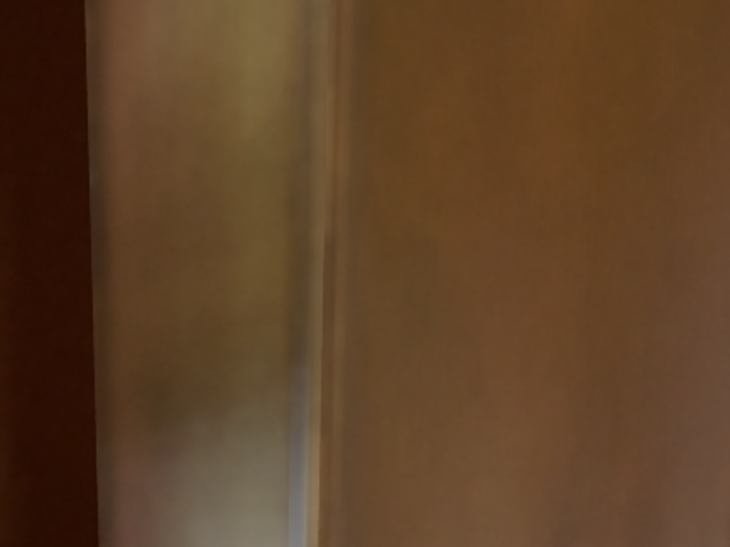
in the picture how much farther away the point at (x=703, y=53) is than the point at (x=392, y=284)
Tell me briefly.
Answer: It's 3.9 inches deeper.
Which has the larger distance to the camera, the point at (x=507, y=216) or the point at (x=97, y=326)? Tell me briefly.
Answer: the point at (x=507, y=216)
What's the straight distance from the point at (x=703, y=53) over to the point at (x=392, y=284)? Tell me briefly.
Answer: It comes to 4.4 inches.
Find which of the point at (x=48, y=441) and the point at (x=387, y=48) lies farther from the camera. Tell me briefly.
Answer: The point at (x=48, y=441).
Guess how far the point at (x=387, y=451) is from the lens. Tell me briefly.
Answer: Its depth is about 4.4 inches.
